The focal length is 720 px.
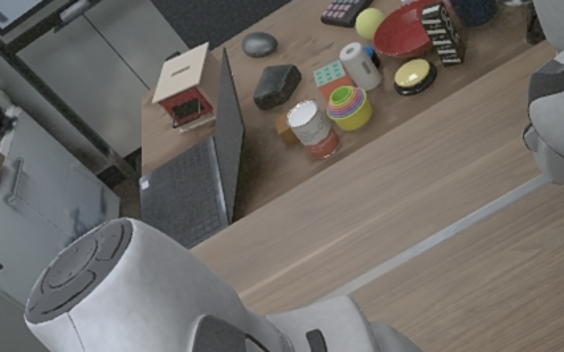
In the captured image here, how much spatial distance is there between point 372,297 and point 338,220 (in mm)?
175

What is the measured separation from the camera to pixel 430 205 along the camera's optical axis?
1.086 m

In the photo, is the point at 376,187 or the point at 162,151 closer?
the point at 376,187

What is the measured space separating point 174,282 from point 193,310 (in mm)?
17

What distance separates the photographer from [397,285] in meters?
1.023

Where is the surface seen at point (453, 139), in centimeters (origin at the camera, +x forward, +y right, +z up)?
(115.1, 27.2, 5.8)

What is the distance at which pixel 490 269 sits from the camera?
0.959 metres

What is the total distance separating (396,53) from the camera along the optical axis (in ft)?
4.550

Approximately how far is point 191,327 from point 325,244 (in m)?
0.815

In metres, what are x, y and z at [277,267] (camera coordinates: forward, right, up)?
(1.175, -0.008, -0.149)

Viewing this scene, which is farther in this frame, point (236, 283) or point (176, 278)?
point (236, 283)

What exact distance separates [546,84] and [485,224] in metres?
0.463

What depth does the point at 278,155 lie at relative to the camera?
1459 millimetres

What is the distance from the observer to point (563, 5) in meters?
0.631

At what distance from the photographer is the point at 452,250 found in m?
1.012

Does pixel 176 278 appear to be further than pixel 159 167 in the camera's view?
No

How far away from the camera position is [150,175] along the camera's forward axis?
1.640 m
